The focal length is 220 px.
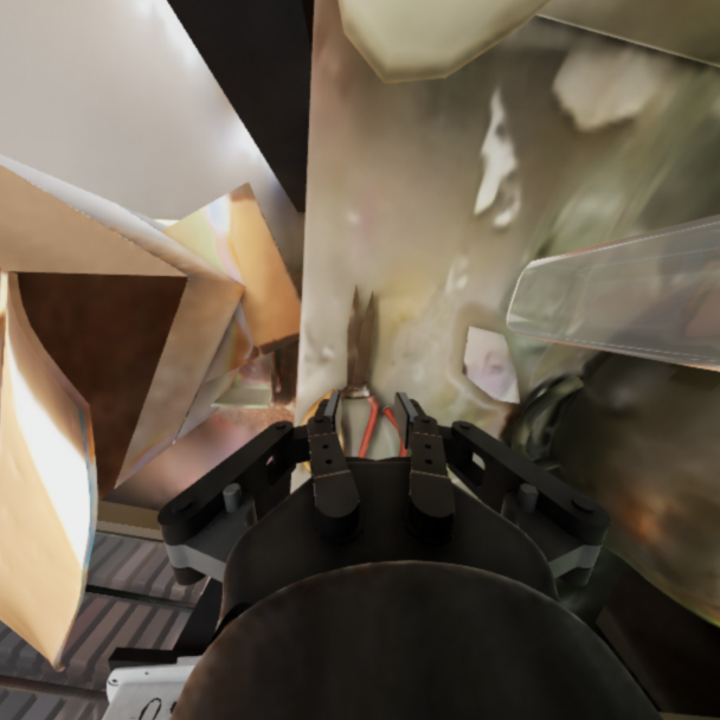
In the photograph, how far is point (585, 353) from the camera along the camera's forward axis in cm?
21.8

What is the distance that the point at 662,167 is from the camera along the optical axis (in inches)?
7.20

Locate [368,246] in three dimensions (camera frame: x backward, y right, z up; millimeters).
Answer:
(-193, 8, 97)

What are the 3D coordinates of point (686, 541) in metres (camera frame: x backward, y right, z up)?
(-0.156, 0.230, -0.129)

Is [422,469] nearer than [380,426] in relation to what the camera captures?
Yes

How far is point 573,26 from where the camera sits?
0.16m

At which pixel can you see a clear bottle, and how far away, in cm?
[662,313], 9.9 cm

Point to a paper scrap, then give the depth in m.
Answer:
(483, 367), 0.215 m

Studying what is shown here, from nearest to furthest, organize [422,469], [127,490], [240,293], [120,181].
[422,469] < [240,293] < [120,181] < [127,490]

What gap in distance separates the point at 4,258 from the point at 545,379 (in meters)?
0.49

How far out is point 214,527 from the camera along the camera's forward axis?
68 millimetres

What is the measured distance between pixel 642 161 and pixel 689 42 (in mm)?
61

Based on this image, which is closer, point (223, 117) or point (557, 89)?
point (557, 89)

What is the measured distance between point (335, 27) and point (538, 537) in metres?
0.31

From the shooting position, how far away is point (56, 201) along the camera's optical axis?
1.017ft

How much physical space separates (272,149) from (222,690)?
627 millimetres

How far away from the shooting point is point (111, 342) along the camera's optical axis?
0.29 meters

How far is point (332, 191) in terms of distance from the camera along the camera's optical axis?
182 millimetres

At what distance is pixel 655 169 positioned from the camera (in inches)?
7.21
